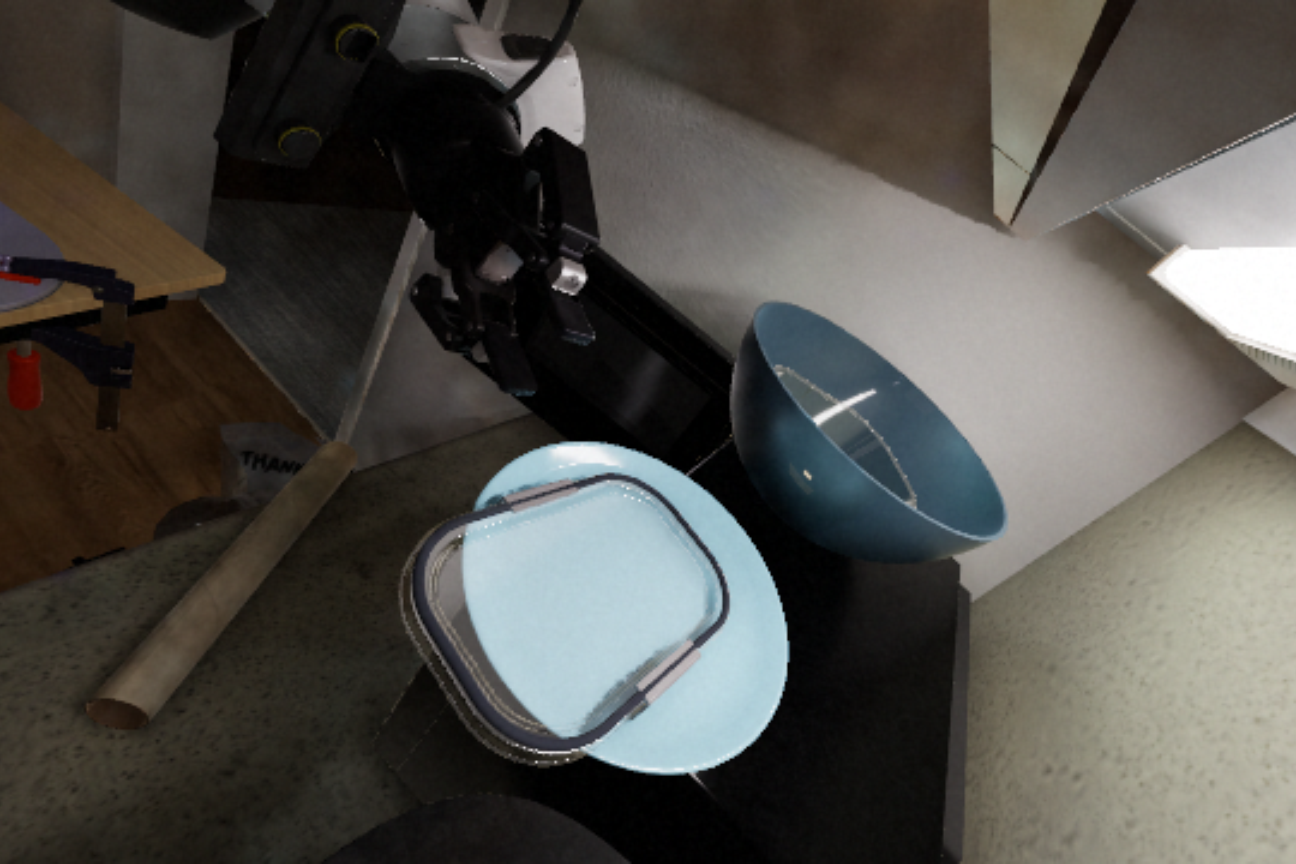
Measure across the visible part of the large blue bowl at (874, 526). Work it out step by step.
Actual size ≈ 23.6 cm
Edge pixels: (742, 344), (953, 556)
Size in the image = √((953 − 742)² + (556 − 344)²) = 299 px
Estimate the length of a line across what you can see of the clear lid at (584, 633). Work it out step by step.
Actual size ≈ 13.4 cm
Edge pixels: (487, 506), (643, 710)
Size in the image = √((643 − 487)² + (710 − 506)²) = 257 px
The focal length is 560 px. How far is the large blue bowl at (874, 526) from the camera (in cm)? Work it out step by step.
Depth = focal length × actual size / size in the image = 560 × 23.6 / 299 = 44.2 cm
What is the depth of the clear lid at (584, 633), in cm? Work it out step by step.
Depth = focal length × actual size / size in the image = 560 × 13.4 / 257 = 29.2 cm
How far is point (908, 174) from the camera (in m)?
0.633
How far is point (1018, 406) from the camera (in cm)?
64.9
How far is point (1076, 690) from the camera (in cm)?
45.8
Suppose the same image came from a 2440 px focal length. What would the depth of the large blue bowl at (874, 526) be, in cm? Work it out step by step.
Depth = focal length × actual size / size in the image = 2440 × 23.6 / 299 = 192.6 cm
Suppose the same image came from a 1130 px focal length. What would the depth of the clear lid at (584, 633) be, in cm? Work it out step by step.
Depth = focal length × actual size / size in the image = 1130 × 13.4 / 257 = 58.9 cm
